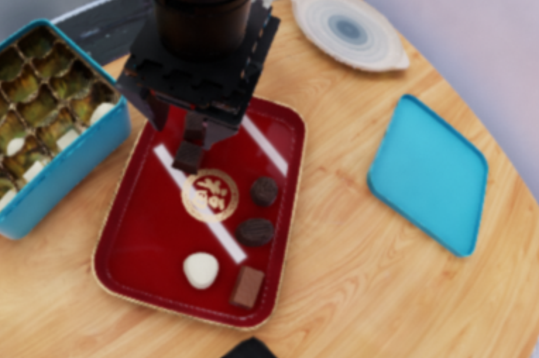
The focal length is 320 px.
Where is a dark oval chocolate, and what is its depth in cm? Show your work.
Location: (256, 231)
Endpoints: (234, 232), (273, 232)
Span in pixels = 273 - 234 = 39 px
Physical span ≈ 3.6 cm
Distance from the camera = focal length × physical span / span in pixels = 320 × 3.6 / 39 = 29.5 cm
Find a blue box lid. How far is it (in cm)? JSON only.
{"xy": [435, 171], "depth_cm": 39.3}
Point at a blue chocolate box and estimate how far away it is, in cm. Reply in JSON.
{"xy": [54, 192], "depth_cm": 26.0}
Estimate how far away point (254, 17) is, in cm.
20.3
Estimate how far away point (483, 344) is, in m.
0.304
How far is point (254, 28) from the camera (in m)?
0.201
